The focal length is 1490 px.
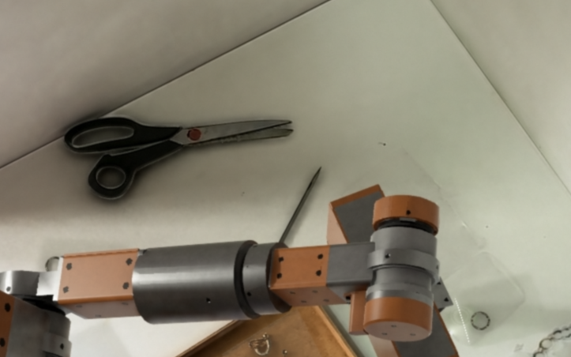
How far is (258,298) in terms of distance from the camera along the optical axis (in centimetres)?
104.9

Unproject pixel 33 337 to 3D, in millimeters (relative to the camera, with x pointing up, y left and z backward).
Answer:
(-118, 187, -1110)

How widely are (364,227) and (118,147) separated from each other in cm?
34.0

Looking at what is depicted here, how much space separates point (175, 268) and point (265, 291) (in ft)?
0.241

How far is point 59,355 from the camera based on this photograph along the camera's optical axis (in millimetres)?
1127

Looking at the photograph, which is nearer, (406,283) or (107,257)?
(406,283)

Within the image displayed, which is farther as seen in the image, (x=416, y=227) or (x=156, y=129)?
(x=156, y=129)

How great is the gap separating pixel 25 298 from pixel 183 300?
0.464ft

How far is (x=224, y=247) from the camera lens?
107.0cm

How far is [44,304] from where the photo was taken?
3.725 feet

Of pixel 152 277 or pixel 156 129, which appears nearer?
pixel 152 277

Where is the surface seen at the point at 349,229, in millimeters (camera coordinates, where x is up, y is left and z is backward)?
(-40, -50, -1174)

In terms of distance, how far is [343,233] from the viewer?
117.3 cm

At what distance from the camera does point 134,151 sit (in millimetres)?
1420

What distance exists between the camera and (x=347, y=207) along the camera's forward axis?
3.877 feet

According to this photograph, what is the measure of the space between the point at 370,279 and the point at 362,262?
0.015m

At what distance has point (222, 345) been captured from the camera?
135.4 cm

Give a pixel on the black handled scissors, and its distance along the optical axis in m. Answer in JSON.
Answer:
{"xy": [178, 138], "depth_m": 1.430}
